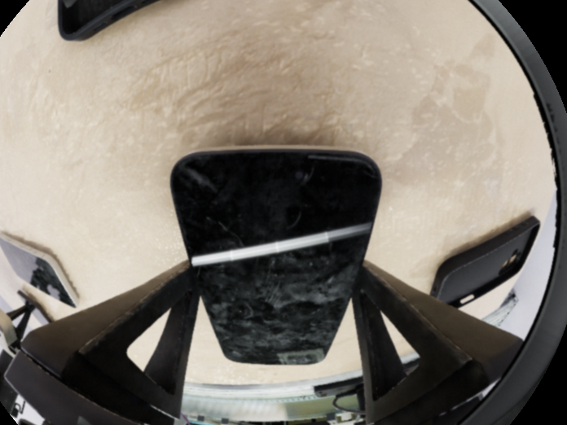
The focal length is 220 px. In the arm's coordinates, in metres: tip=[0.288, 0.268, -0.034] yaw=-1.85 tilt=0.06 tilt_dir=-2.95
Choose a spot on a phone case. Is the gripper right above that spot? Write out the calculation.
Phone case: at (485, 259)
Spot straight below the gripper: (274, 241)
Gap right in the image ≈ 0.189 m
Gap up in the image ≈ -0.029 m
Image right, in the arm's axes = (cos(yaw), sin(yaw)) = (cos(-1.85), sin(-1.85)) = (-0.276, -0.961)
Image up, in the arm's axes = (-sin(yaw), cos(yaw)) = (0.961, -0.276)
Move = gap right * image right + gap up * image up = 0.189 * (-0.276, -0.961) + (-0.029) * (0.961, -0.276) = (-0.080, -0.174) m
New position = tip + move = (0.288, 0.268) + (-0.080, -0.174) = (0.208, 0.094) m
Distance to move = sqrt((-0.080)^2 + (-0.174)^2) = 0.192 m
Lined up (within 0.02 m)? 0.192 >= 0.02, so no
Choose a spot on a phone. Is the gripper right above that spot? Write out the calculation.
Phone: at (47, 278)
Spot straight below the gripper: (274, 241)
Gap right in the image ≈ -0.224 m
Gap up in the image ≈ -0.045 m
Image right, in the arm's axes = (cos(yaw), sin(yaw)) = (cos(-1.85), sin(-1.85)) = (-0.276, -0.961)
Image up, in the arm's axes = (-sin(yaw), cos(yaw)) = (0.961, -0.276)
Move = gap right * image right + gap up * image up = -0.224 * (-0.276, -0.961) + (-0.045) * (0.961, -0.276) = (0.019, 0.228) m
New position = tip + move = (0.288, 0.268) + (0.019, 0.228) = (0.307, 0.496) m
Distance to move = sqrt(0.019^2 + 0.228^2) = 0.229 m
Lined up (within 0.02 m)? 0.229 >= 0.02, so no
